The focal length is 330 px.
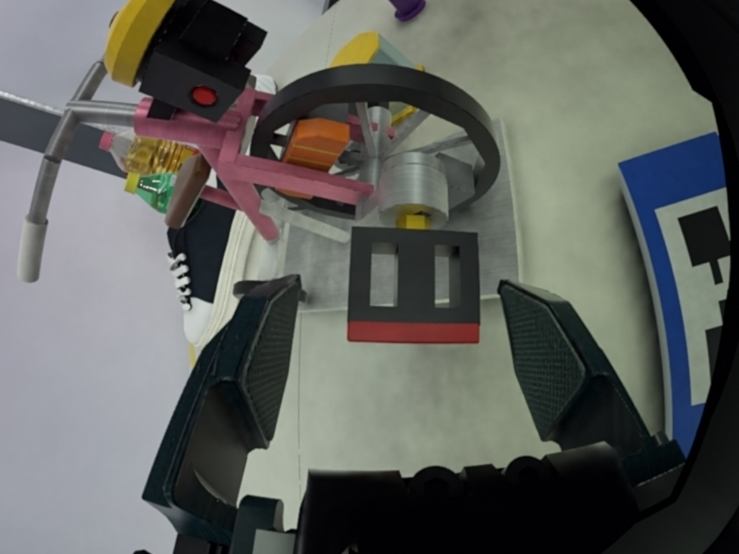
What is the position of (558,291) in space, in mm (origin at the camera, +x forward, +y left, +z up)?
(167, -108, -8)

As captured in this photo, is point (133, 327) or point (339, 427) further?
point (133, 327)

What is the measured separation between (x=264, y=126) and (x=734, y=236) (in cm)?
15.0

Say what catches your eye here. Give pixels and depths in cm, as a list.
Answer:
- black slotted block (385, 322): 10.8 cm

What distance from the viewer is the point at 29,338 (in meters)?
0.35

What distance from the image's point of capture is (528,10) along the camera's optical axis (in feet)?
0.67

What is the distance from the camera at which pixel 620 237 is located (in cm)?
14.5

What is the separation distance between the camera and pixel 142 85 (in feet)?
0.27

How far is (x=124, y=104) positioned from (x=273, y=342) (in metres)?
0.14

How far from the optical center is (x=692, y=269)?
3.69 inches

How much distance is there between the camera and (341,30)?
0.44 m

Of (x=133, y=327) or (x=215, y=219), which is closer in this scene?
(x=215, y=219)

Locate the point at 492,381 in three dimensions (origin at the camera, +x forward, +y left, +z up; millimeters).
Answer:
(184, -75, -64)

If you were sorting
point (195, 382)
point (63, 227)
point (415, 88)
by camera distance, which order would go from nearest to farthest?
1. point (195, 382)
2. point (415, 88)
3. point (63, 227)

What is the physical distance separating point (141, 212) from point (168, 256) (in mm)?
273

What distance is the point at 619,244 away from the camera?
0.14 m

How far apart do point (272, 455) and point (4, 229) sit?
0.64 metres

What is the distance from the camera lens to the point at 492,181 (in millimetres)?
163
